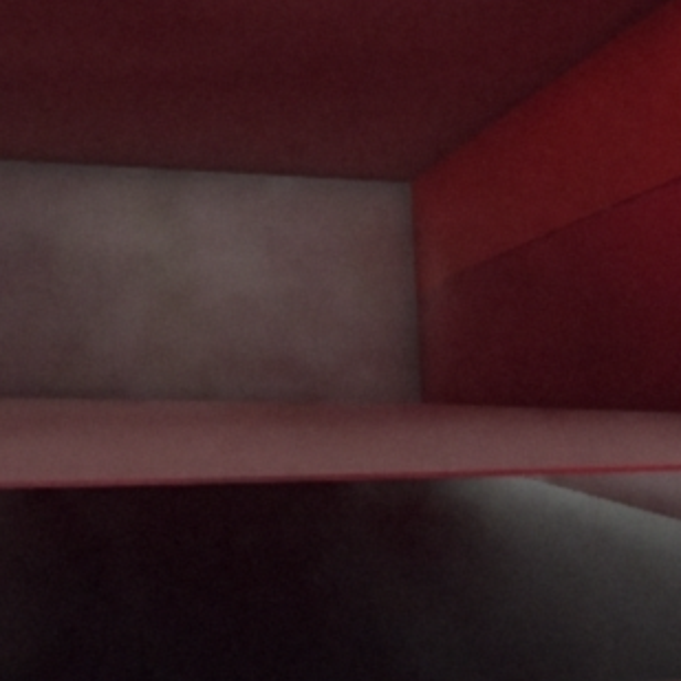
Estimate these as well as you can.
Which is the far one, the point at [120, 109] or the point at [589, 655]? point at [120, 109]
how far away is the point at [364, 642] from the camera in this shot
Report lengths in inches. 3.5
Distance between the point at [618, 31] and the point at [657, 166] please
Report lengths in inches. 2.0
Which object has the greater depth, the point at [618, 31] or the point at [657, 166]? point at [618, 31]
